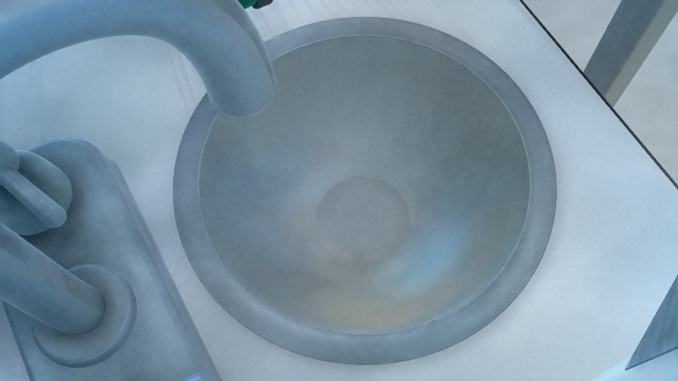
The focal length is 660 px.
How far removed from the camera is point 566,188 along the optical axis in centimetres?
27.6

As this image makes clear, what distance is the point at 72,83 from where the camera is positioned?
0.305 meters

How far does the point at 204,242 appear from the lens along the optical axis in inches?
10.64

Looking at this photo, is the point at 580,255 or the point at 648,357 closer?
the point at 648,357

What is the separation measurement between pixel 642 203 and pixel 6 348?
26.0 cm

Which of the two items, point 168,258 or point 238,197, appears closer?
point 168,258

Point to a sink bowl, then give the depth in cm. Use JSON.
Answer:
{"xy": [371, 159], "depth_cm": 34.7}

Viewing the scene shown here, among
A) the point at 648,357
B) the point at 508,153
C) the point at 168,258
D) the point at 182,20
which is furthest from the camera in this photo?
the point at 508,153

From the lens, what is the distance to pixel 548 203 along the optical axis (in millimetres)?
273

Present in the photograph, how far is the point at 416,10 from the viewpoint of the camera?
1.038 ft

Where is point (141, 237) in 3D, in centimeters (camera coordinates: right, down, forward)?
(-7.7, 1.8, 26.0)

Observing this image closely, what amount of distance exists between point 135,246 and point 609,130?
0.204 metres

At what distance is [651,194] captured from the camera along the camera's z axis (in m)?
0.274

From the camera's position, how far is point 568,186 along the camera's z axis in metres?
0.277

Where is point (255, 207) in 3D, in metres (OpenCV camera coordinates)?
(-0.040, 0.008, 0.321)

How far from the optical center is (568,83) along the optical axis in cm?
29.7

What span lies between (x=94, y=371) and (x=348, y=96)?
176 mm

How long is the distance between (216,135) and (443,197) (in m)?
0.116
